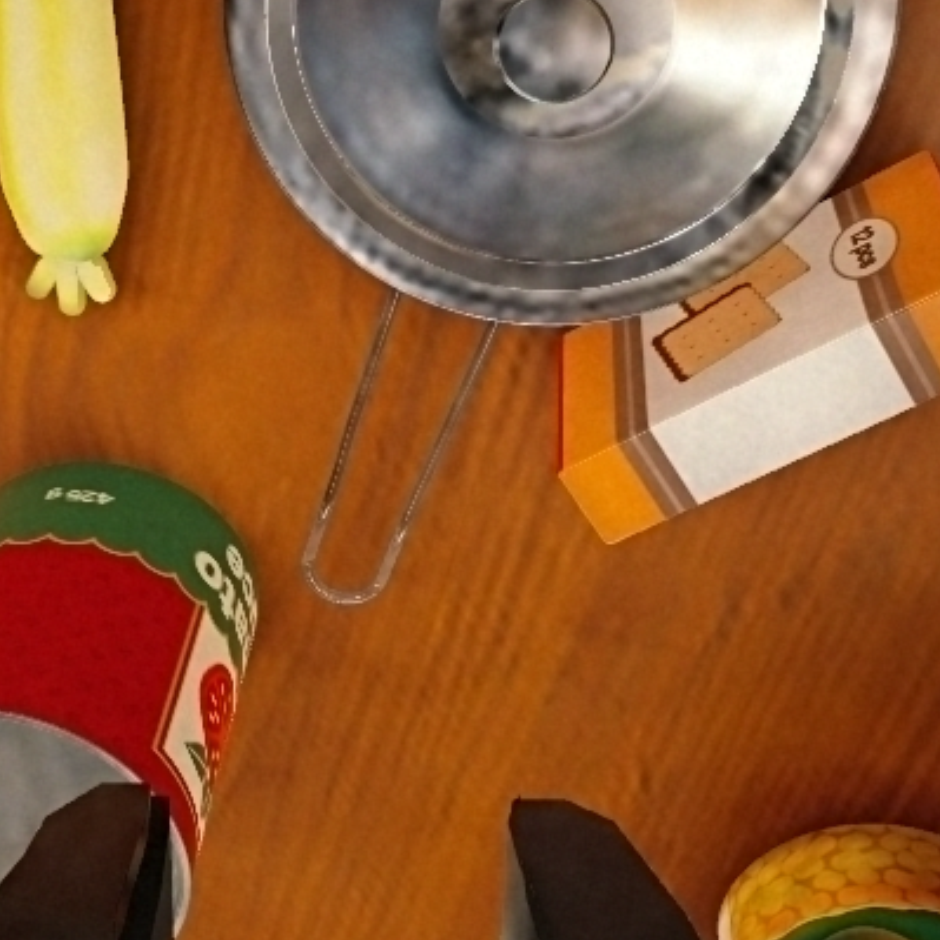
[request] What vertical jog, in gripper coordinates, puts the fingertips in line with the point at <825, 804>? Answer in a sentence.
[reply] The gripper should go 7.4 centimetres down.
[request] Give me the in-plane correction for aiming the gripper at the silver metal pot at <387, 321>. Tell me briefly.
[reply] About 0.7 centimetres right and 4.4 centimetres up.
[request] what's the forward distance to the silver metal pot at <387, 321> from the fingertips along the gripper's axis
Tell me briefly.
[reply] 11.3 centimetres along the approach axis.
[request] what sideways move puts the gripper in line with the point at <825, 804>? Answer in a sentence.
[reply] It comes to 10.5 centimetres right.
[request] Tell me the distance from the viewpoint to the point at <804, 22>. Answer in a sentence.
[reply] It's about 25.9 centimetres away.
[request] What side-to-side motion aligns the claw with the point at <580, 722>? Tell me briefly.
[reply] 5.0 centimetres right.
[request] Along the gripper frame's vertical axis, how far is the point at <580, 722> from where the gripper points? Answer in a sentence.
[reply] Move 5.4 centimetres down.
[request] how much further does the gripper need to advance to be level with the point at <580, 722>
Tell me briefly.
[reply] The point at <580, 722>: 16.5 centimetres.
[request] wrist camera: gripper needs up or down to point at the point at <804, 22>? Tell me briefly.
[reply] Should be up.
